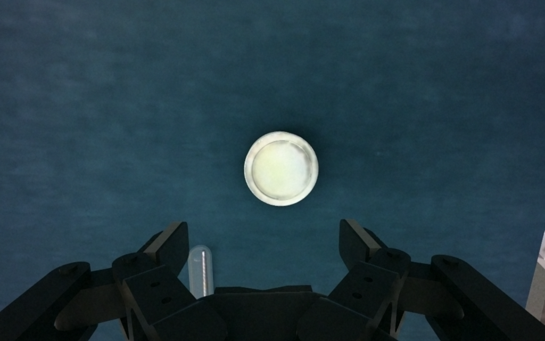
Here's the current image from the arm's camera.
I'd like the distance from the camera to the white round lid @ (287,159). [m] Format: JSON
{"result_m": 0.199}
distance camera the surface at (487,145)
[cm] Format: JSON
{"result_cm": 23.6}
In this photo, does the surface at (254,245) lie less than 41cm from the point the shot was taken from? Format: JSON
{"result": true}
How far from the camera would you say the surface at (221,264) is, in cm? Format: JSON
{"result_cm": 24.5}
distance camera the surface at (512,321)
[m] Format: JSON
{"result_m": 0.064}
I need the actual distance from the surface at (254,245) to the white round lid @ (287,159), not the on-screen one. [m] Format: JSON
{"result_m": 0.097}
